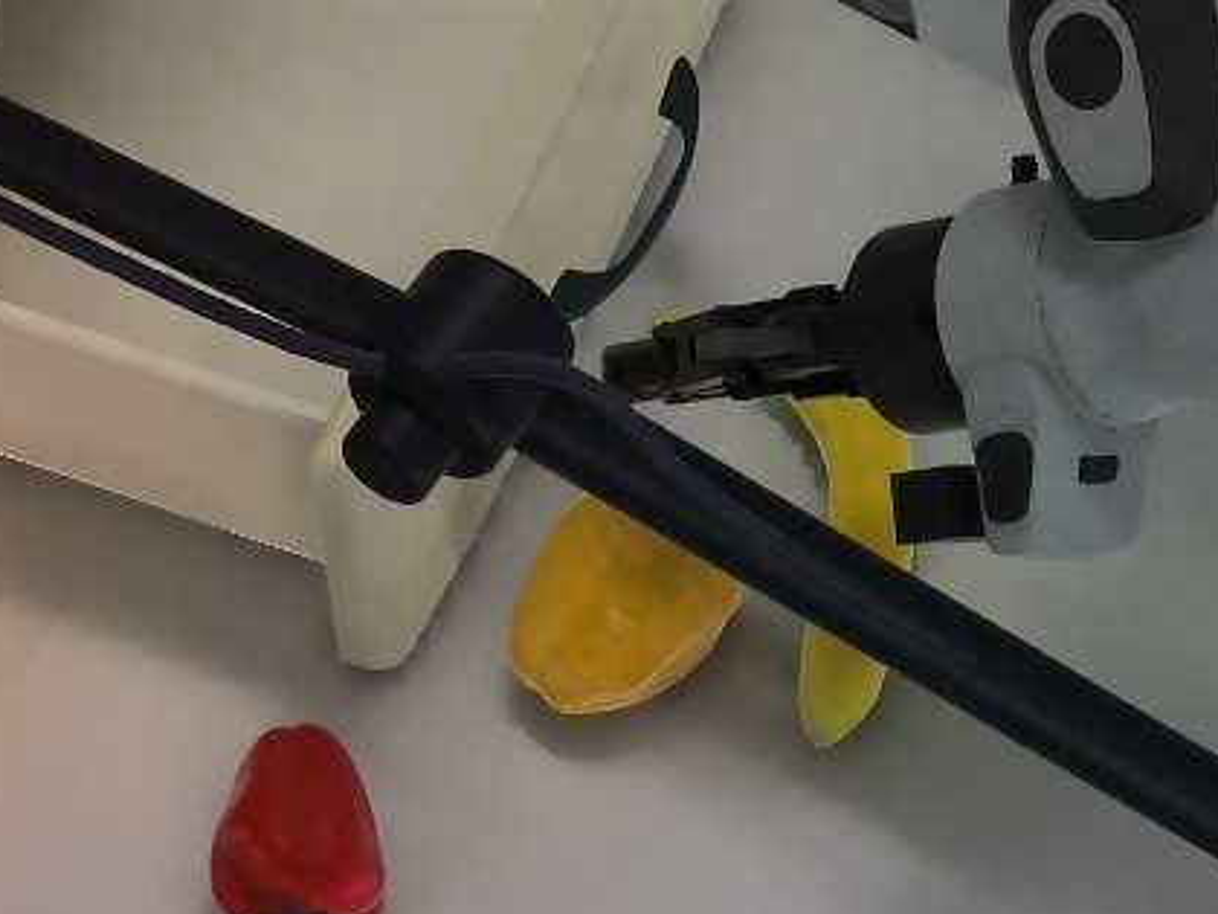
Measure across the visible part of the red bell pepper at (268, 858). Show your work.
True size ≈ 6.5 cm
Endpoints: (211, 887), (370, 808)
Size in the image = sqrt((370 - 211)^2 + (887 - 808)^2) = 178 px
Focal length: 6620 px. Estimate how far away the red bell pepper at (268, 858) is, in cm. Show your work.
Depth = focal length * true size / size in the image = 6620 * 6.5 / 178 = 241.7 cm
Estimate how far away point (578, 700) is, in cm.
247.0
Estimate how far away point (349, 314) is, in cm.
154.5
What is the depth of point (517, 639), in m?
2.473
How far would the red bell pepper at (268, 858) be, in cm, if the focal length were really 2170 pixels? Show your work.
Depth = focal length * true size / size in the image = 2170 * 6.5 / 178 = 79.2 cm
